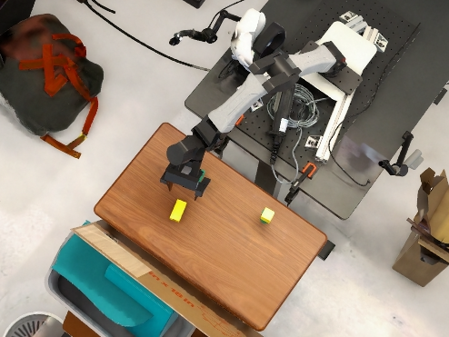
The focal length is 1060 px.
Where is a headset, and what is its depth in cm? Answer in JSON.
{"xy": [251, 17], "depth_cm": 309.9}
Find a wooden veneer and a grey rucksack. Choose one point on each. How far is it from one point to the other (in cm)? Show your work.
Wooden veneer: at (105, 243), depth ≈ 294.8 cm
Grey rucksack: at (54, 74), depth ≈ 381.1 cm
Difference across the image ≈ 63.2 cm
Depth difference = 381.1 - 294.8 = 86.3 cm
Distance = √(difference across the image² + depth difference²) = √(63.2² + 86.3²) = 107.0 cm
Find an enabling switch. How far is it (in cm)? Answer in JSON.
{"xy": [278, 110], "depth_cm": 311.3}
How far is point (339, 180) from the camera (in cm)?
312.4
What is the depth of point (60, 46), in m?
3.871
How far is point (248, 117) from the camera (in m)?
3.145
